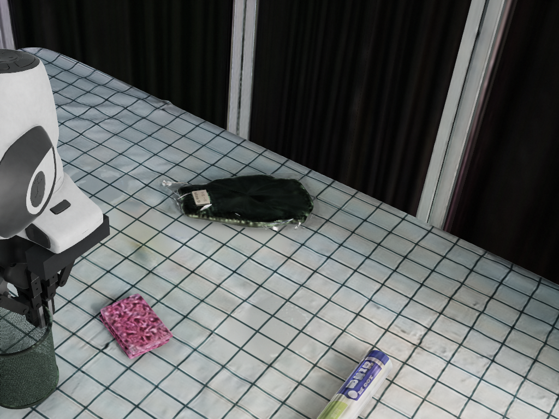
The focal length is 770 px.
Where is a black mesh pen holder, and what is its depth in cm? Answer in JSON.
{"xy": [22, 390], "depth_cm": 88.1}
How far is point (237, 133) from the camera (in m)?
1.894
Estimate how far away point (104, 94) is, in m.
1.501
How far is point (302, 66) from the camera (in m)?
1.562
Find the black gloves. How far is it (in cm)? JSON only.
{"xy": [265, 205], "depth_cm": 124.3}
